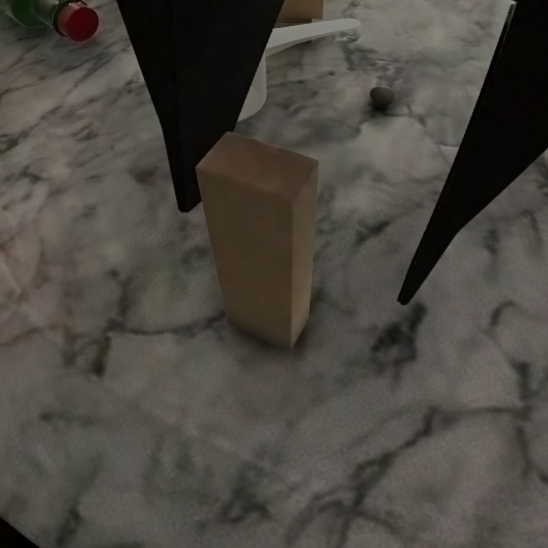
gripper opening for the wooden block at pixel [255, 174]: 3 cm
